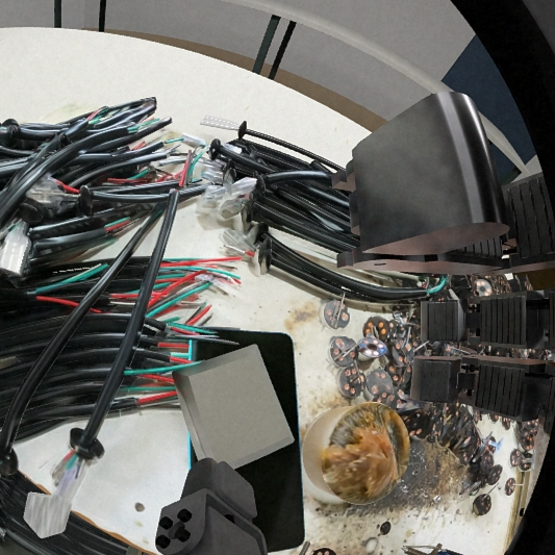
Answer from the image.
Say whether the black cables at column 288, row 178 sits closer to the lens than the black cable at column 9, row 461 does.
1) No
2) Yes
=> 1
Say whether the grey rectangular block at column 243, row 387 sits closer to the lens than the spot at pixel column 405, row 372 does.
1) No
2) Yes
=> 2
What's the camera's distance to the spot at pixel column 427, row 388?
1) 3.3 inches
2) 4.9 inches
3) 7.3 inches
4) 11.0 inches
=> 2
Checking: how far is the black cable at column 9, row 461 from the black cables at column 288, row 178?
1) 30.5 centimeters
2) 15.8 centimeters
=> 1
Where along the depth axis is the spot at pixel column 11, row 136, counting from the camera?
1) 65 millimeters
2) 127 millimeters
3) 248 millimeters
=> 2
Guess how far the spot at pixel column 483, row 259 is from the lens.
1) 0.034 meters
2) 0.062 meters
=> 2
